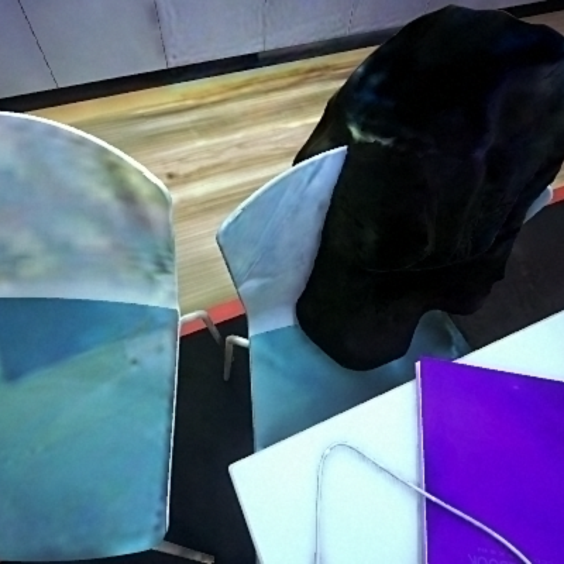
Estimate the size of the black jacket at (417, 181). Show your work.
Real span ≈ 49.6 cm
Edge pixels: (326, 353), (508, 12)
Span in the image = √((508 - 326)² + (353 - 12)²) = 387 px
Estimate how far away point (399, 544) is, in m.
0.34
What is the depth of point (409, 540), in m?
0.34
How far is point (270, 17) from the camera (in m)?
1.77
